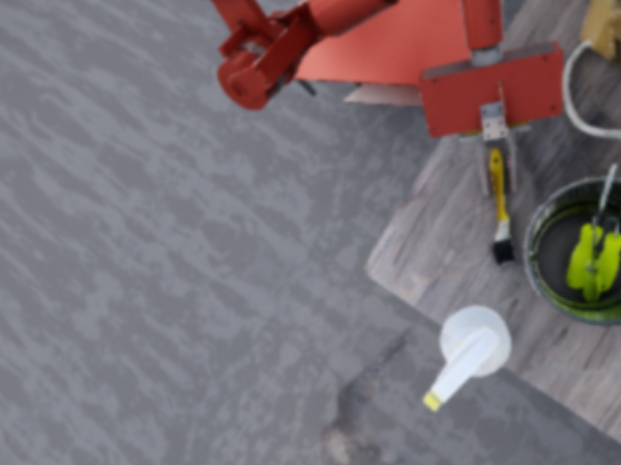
i need the depth for the paint brush at [504, 238]
Answer in inches. Answer in JSON.

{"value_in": 21.5}

Compute the norm of the vector from the green screwdriver at [580, 262] to the paint brush at [504, 238]. Answer in inches. Answer in JSON.

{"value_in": 4.5}

What's the depth to the green screwdriver at [580, 262] (inches)? Answer in JSON.

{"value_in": 17.8}

Tell me how far into the scene the spot at pixel [290, 304] sits, measured from the camera. Answer in inches. Answer in JSON.

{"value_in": 58.4}

